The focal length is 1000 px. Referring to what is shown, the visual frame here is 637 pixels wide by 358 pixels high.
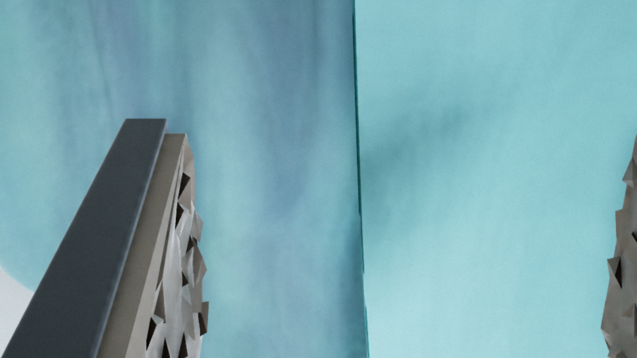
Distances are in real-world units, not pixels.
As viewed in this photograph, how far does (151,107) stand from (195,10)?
1.9cm

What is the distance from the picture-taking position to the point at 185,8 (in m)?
0.120

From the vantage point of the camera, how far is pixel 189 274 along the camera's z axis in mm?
96

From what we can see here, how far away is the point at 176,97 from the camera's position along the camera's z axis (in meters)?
0.132

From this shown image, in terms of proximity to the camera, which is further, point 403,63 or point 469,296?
point 469,296

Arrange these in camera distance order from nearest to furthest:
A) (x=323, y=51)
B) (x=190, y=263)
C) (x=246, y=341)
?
1. (x=190, y=263)
2. (x=323, y=51)
3. (x=246, y=341)

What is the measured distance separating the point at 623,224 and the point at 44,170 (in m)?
0.087

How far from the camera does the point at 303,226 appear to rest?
0.462 ft

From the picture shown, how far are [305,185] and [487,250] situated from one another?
0.089 feet

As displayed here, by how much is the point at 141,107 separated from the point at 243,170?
16 mm

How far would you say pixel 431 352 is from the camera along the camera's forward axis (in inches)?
5.33

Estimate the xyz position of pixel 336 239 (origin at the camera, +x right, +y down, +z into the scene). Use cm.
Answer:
(0.3, 0.8, 13.8)

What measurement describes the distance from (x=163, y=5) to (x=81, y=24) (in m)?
0.018

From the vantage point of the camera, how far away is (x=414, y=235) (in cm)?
11.6

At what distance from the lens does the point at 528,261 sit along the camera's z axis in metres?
0.126

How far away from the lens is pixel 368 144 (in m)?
0.101

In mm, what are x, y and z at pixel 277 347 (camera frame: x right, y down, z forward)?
(-7, 29, 169)

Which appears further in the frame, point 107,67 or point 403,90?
point 107,67

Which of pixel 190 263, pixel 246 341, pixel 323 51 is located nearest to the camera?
pixel 190 263

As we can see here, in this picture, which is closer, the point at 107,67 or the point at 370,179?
the point at 370,179

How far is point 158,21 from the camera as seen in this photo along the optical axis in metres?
0.122

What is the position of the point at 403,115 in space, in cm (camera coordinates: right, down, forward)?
(0.9, -0.6, 10.1)

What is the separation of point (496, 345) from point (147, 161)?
68mm
